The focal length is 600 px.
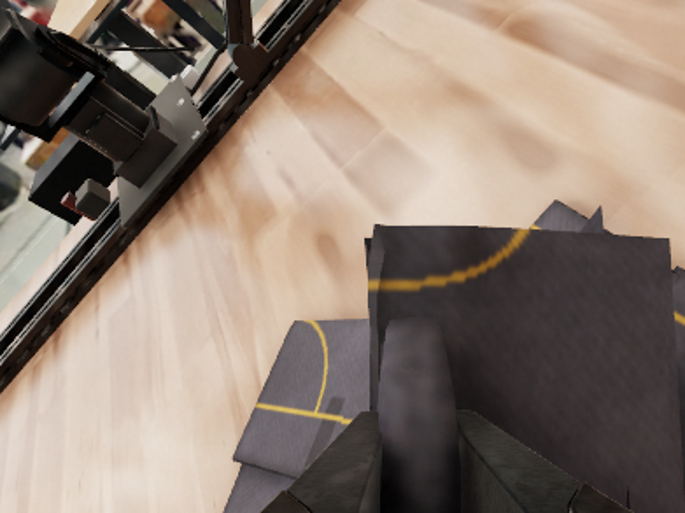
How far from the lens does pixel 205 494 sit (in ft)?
1.11

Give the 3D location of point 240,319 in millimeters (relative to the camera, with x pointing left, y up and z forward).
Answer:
(67, -43, 408)

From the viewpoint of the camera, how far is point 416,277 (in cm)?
11.3

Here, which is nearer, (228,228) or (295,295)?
(295,295)

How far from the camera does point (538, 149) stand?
11.57 inches

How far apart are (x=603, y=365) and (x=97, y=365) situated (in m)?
0.49

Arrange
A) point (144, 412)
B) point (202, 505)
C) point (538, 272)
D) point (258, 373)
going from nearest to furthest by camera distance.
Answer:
point (538, 272) < point (202, 505) < point (258, 373) < point (144, 412)

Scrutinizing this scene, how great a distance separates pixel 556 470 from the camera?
0.08m

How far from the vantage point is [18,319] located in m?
0.69

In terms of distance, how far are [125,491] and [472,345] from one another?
1.168 ft

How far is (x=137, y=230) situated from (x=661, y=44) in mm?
502

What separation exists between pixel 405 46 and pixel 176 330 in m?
0.27

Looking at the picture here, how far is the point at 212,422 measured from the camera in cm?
36.9

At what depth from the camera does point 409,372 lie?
9.7cm

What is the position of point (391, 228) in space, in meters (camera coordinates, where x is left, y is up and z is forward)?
(-0.009, 0.005, 0.113)

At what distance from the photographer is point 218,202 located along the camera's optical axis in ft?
1.75

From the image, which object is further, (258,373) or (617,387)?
(258,373)

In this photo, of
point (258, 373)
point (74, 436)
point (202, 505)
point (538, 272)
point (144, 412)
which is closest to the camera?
point (538, 272)

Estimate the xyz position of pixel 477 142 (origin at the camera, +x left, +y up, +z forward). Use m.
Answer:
(-0.075, 0.063, 0.330)

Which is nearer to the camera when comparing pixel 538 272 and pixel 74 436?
pixel 538 272

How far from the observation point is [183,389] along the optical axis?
16.26 inches

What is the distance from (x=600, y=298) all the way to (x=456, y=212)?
185 millimetres
